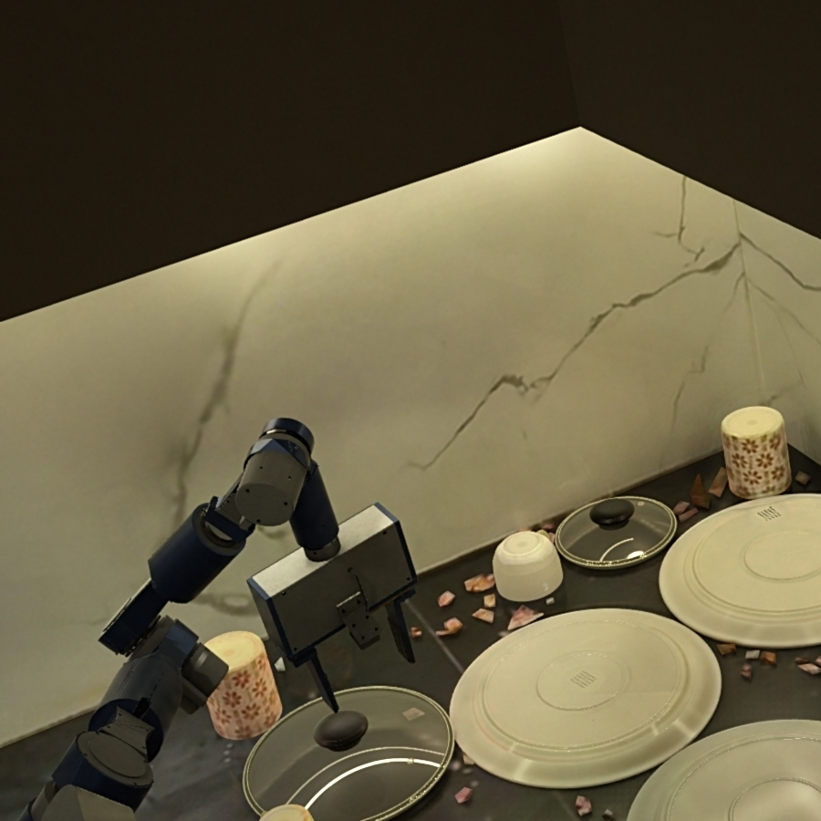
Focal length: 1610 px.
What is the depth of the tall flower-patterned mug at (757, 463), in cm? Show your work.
Actual span ~ 11.9 cm
Edge pixels: (749, 406), (762, 497)
Span in pixels = sqrt((762 - 749)**2 + (497 - 406)**2) = 92 px
Depth = focal length * actual span / span in pixels = 1610 * 11.9 / 92 = 208.2 cm
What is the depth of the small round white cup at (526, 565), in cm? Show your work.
Actual span ~ 8.8 cm
Edge pixels: (519, 532), (534, 600)
Span in pixels = sqrt((534 - 519)**2 + (600 - 532)**2) = 70 px
Depth = focal length * actual span / span in pixels = 1610 * 8.8 / 70 = 202.4 cm
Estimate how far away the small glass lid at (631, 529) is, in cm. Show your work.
Actual span ~ 15.5 cm
Edge pixels: (555, 545), (675, 521)
Span in pixels = sqrt((675 - 555)**2 + (545 - 521)**2) = 122 px
Depth = focal length * actual span / span in pixels = 1610 * 15.5 / 122 = 204.5 cm
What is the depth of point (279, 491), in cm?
142.1
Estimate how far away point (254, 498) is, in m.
1.430
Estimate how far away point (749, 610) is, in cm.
183.2
